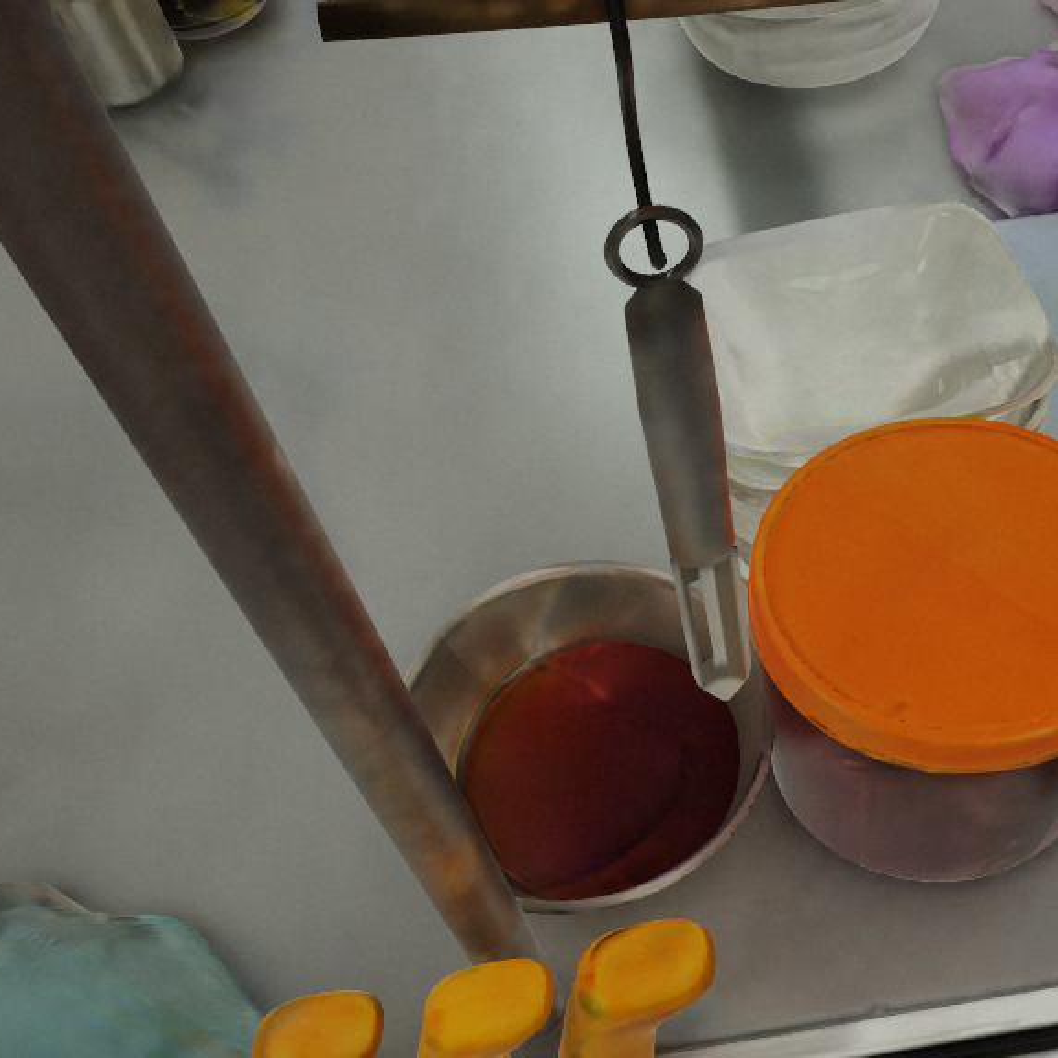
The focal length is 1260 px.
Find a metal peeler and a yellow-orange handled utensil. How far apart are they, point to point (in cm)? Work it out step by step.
Metal peeler: pixel (684, 471), depth ~ 26.6 cm
Yellow-orange handled utensil: pixel (467, 1016), depth ~ 37.9 cm
Gap in the image plane ~ 17.2 cm
Depth gap = 37.9 - 26.6 = 11.3 cm
Distance = sqrt(gap in the image plane**2 + depth gap**2) = sqrt(17.2**2 + 11.3**2) = 20.6 cm
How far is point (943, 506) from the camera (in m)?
0.458
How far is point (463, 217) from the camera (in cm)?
83.2
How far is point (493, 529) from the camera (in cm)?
66.5
